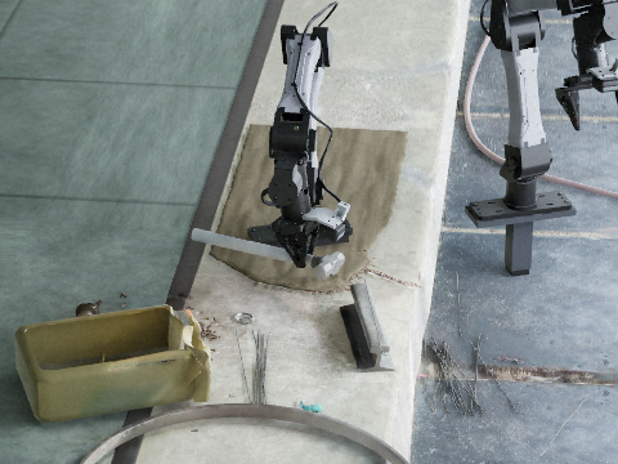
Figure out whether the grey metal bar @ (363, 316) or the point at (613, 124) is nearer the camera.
the grey metal bar @ (363, 316)
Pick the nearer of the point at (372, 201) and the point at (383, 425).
the point at (383, 425)
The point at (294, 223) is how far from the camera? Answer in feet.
14.6ft
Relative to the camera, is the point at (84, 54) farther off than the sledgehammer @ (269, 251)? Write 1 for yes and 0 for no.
1
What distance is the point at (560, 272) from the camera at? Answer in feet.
16.0ft
